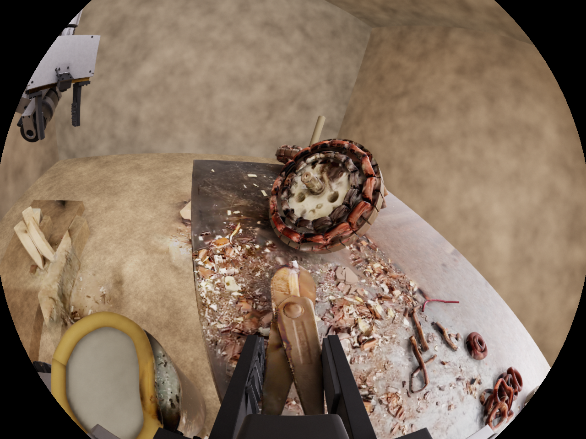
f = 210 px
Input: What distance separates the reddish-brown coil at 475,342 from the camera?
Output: Roughly 159 millimetres from the viewpoint.
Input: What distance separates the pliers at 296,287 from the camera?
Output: Roughly 166 millimetres from the viewpoint.
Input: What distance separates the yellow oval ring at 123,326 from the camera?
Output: Roughly 307 millimetres from the viewpoint.
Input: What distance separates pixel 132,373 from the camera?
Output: Roughly 253 millimetres from the viewpoint.
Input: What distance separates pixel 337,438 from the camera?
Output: Roughly 23 millimetres from the viewpoint.
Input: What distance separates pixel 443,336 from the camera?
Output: Roughly 184 millimetres from the viewpoint.
